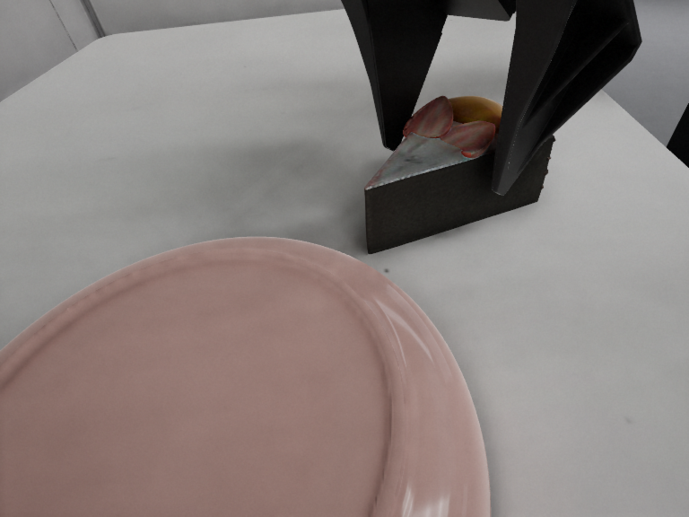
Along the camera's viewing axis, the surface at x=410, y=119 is two hundred sixteen millimetres out.
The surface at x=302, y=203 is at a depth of two hundred forty-eight millimetres.
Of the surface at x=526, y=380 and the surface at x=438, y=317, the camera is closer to the surface at x=526, y=380.
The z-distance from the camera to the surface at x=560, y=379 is one hundred fifty millimetres.
